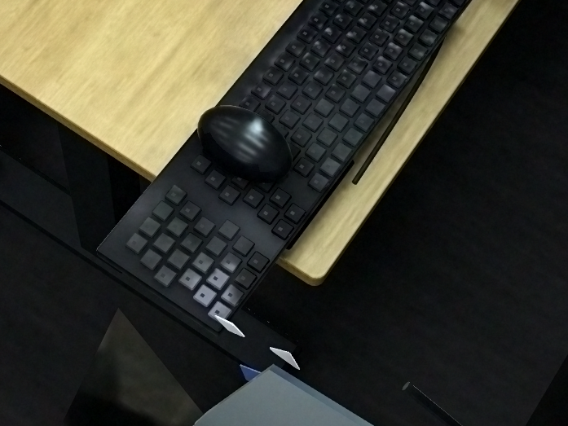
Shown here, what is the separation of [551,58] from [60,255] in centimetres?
91.2

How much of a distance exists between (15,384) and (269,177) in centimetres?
90.4

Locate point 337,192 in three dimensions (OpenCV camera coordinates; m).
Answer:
(0.052, -0.020, 1.181)

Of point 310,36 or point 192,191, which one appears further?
point 310,36

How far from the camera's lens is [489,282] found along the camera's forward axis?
1.974 metres

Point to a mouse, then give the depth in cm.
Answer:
[231, 130], 108.2 cm

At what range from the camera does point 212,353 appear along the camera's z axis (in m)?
1.891

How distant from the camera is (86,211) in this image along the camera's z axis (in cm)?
174.4

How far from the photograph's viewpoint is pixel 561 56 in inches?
84.86

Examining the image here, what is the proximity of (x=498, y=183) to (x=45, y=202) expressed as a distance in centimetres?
74.1

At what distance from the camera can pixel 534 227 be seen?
6.623ft

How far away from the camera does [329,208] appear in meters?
1.173

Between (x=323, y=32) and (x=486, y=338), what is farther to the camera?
(x=486, y=338)

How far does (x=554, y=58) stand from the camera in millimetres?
2153

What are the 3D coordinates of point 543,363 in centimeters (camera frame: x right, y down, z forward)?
(40.7, 23.6, 192.6)

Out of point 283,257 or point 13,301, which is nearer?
point 283,257

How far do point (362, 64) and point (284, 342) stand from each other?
2.607 feet

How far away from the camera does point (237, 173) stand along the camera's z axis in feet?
3.577
